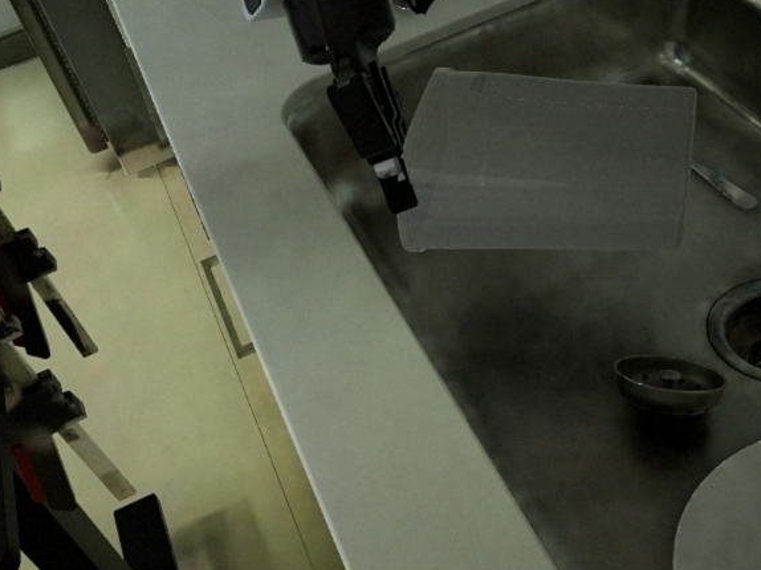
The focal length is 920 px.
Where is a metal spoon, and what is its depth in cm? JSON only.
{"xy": [721, 182], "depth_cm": 82.7}
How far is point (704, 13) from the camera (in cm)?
88.0
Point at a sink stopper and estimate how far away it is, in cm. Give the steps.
Pixel: (647, 398)
Endpoints: (618, 390), (723, 390)
Apparent size = 723 - 618 = 105 px
Actual size ~ 7.1 cm
Depth = focal length * actual size / apparent size = 920 * 7.1 / 105 = 62.2 cm
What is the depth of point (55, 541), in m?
0.97
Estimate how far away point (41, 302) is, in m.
2.09
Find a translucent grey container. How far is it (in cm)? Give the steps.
Pixel: (614, 150)
Endpoints: (400, 157), (689, 180)
Apparent size = sqrt((689 - 400)**2 + (180 - 157)**2) = 290 px
Actual size ~ 20.1 cm
Depth = focal length * actual size / apparent size = 920 * 20.1 / 290 = 63.8 cm
